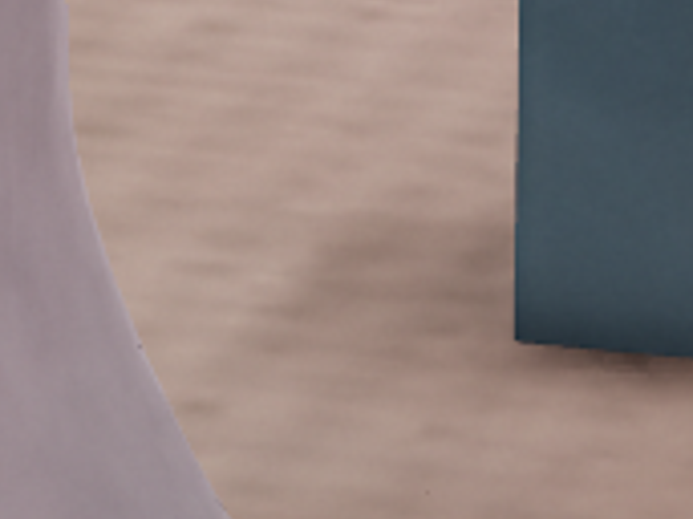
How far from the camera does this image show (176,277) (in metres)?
0.71

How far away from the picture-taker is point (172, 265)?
2.332 feet

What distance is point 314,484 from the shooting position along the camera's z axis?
2.179 feet

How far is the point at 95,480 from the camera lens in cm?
36.9

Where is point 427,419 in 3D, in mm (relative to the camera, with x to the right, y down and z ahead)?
(7, 14, 678)

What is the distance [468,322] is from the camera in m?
0.70

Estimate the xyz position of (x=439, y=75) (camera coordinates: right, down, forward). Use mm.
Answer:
(9, -17, 758)

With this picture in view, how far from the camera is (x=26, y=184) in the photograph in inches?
14.61

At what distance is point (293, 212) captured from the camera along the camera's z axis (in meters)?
0.72

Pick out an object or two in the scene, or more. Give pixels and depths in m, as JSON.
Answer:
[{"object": "blue cube", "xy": [682, 50], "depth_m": 0.680}]

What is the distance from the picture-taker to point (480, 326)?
69.8 centimetres
